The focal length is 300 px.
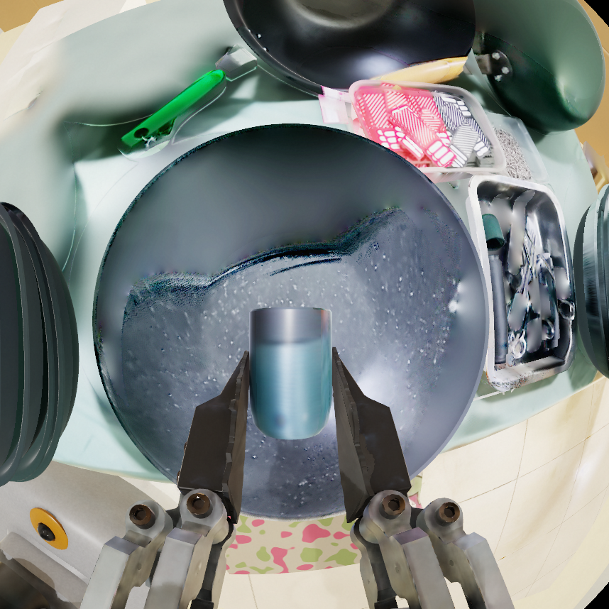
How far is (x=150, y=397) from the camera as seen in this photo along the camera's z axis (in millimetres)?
226

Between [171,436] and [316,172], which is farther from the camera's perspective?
[316,172]

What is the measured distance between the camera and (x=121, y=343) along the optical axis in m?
0.22

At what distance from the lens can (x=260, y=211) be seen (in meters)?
0.27

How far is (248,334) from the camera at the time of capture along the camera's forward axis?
0.934 feet

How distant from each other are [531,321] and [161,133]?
1.674ft

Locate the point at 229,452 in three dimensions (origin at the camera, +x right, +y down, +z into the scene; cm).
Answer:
(-1.7, 3.6, 6.3)

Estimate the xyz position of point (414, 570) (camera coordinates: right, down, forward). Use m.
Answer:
(0.021, 0.047, 0.035)

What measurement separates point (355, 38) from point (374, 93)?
151mm

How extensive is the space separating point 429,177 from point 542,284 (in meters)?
0.21

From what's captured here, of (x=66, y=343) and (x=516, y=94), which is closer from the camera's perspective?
(x=66, y=343)

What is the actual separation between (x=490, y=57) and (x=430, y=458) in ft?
1.69

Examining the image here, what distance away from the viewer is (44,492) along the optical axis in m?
0.30

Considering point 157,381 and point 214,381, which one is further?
point 214,381

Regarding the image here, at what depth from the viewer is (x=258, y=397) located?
94 millimetres

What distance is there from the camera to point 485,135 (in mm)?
293

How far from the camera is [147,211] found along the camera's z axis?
21.5cm
